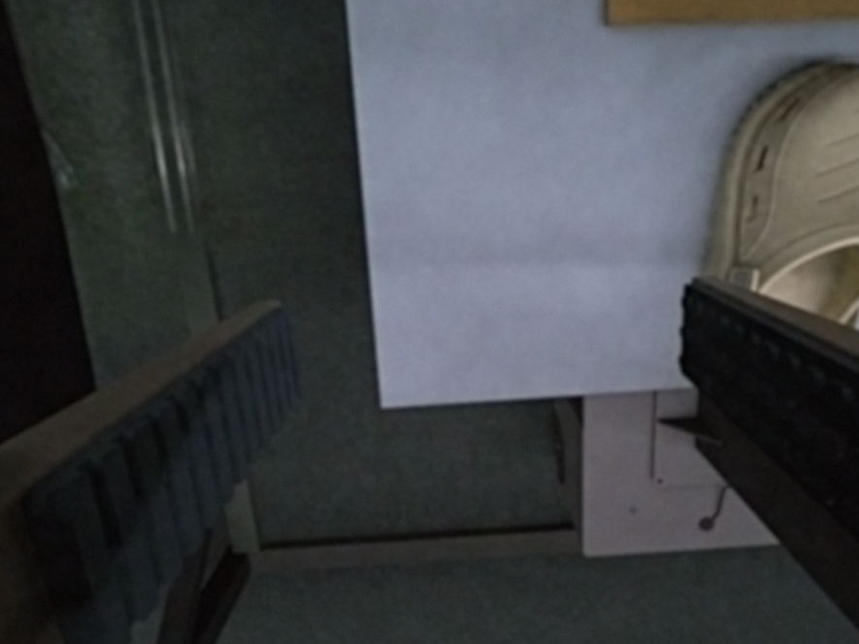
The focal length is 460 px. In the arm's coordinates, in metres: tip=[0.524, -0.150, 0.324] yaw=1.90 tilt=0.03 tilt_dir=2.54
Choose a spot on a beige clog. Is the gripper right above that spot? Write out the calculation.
Beige clog: at (787, 153)
Spot straight below the gripper: (462, 216)
Error right in the image ≈ 0.230 m
Error up in the image ≈ 0.034 m
Image right, in the arm's axes = (cos(yaw), sin(yaw)) = (cos(1.90), sin(1.90)) = (-0.323, 0.946)
Image up, in the arm's axes = (-sin(yaw), cos(yaw)) = (-0.946, -0.323)
Move = error right · image right + error up · image up = 0.230 · (-0.323, 0.946) + 0.034 · (-0.946, -0.323) = (-0.106, 0.207) m
Goal = tip + move = (0.524, -0.150) + (-0.106, 0.207) = (0.418, 0.057) m
Distance to move = √((-0.106)² + 0.207²) = 0.233 m
Lined up (within 0.02 m)? 0.233 ≥ 0.02, so no
